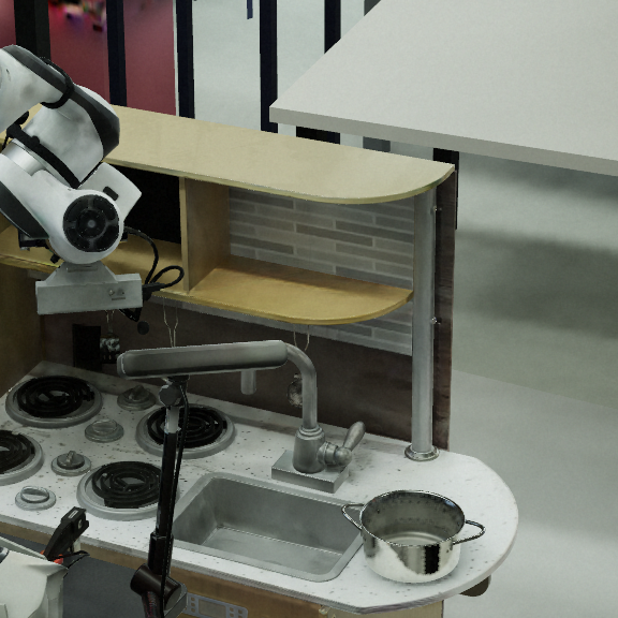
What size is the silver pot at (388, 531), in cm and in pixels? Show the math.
Real size ≈ 13.1 cm
Opposite edges: (363, 549), (466, 519)
Size in the image = √((466 - 363)² + (549 - 519)²) = 107 px
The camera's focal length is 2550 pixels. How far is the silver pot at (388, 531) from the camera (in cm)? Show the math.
Depth = focal length · real size / size in the image = 2550 · 13.1 / 107 = 312.2 cm
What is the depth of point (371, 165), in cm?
320.4
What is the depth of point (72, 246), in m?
3.01
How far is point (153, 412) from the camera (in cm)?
349.8
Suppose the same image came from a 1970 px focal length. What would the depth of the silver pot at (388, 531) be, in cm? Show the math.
Depth = focal length · real size / size in the image = 1970 · 13.1 / 107 = 241.2 cm
